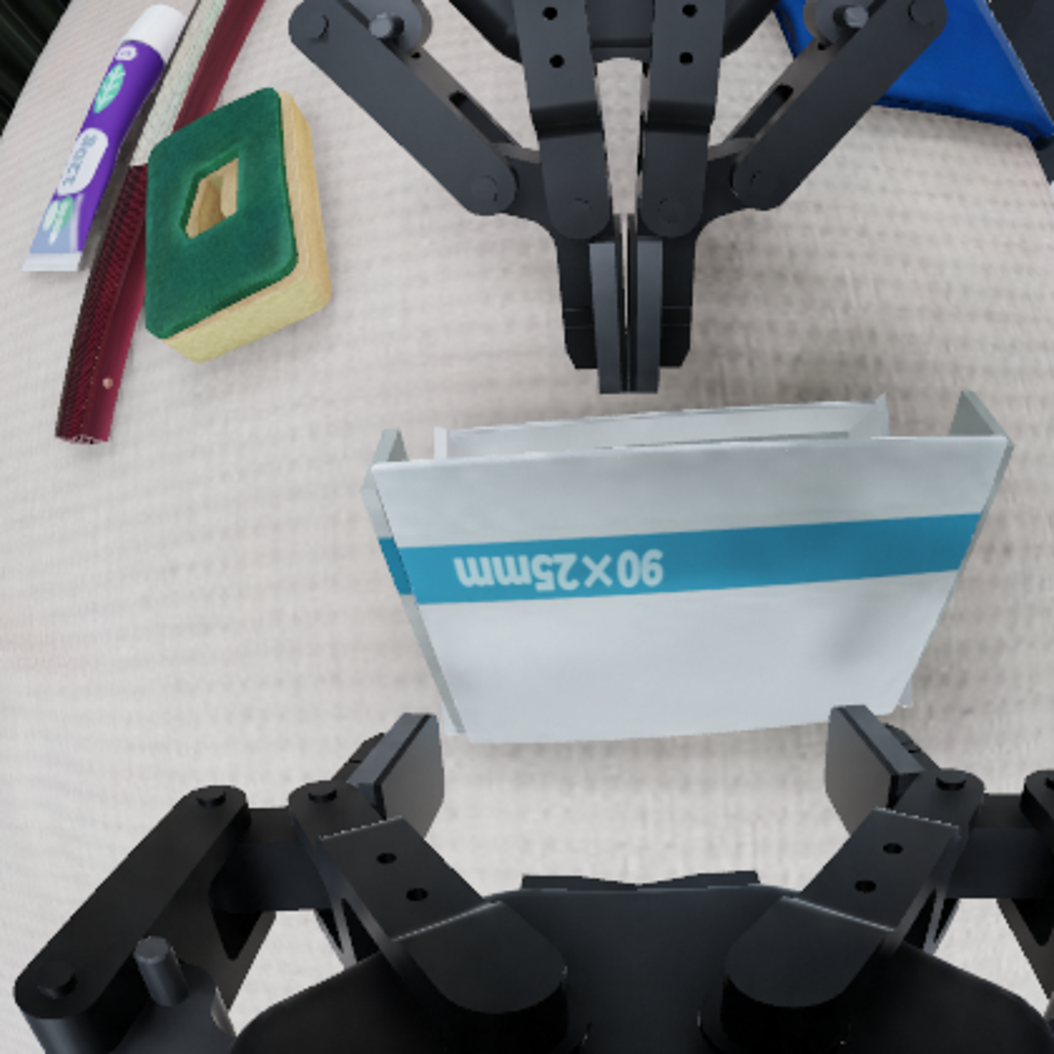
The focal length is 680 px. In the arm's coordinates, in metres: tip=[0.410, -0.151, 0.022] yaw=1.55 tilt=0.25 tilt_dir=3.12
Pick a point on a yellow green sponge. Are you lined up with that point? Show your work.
Yellow green sponge: pixel (249, 284)
Going straight down, the gripper lands at: (633, 726)
Gap right in the picture ≈ -0.132 m
Gap up in the picture ≈ 0.143 m
Picture right, in the arm's axes = (cos(yaw), sin(yaw)) = (cos(1.55), sin(1.55)) = (0.021, 1.000)
Picture up, in the arm's axes = (-sin(yaw), cos(yaw)) = (-1.000, 0.021)
Move = gap right × picture right + gap up × picture up = -0.132 × (0.021, 1.000) + 0.143 × (-1.000, 0.021) = (-0.146, -0.129) m
New position = tip + move = (0.410, -0.151) + (-0.146, -0.129) = (0.264, -0.280) m
Length of the move = √((-0.146)² + (-0.129)²) = 0.195 m
Lined up (within 0.02 m)? 0.195 ≥ 0.02, so no
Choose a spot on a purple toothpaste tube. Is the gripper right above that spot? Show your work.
Purple toothpaste tube: pixel (94, 141)
Going straight down, the gripper lands at: (633, 726)
Gap right in the picture ≈ -0.265 m
Gap up in the picture ≈ 0.259 m
Picture right, in the arm's axes = (cos(yaw), sin(yaw)) = (cos(1.55), sin(1.55)) = (0.021, 1.000)
Picture up, in the arm's axes = (-sin(yaw), cos(yaw)) = (-1.000, 0.021)
Move = gap right × picture right + gap up × picture up = -0.265 × (0.021, 1.000) + 0.259 × (-1.000, 0.021) = (-0.265, -0.260) m
New position = tip + move = (0.410, -0.151) + (-0.265, -0.260) = (0.145, -0.411) m
Length of the move = √((-0.265)² + (-0.260)²) = 0.371 m
Lined up (within 0.02 m)? 0.371 ≥ 0.02, so no
